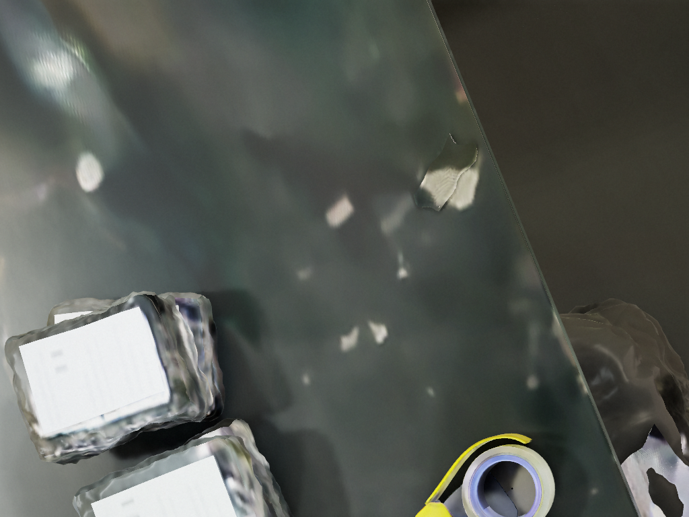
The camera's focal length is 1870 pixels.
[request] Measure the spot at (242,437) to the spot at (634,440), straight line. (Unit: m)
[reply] 0.50 metres.
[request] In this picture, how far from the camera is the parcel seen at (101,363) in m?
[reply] 1.93 metres.
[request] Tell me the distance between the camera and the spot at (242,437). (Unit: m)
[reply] 1.97 metres.
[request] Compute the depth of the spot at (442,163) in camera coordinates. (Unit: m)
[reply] 2.00 metres.
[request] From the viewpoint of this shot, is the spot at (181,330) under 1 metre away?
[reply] No.
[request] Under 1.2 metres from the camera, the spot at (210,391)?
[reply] No.
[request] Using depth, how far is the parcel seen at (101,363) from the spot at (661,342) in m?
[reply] 0.74 metres.
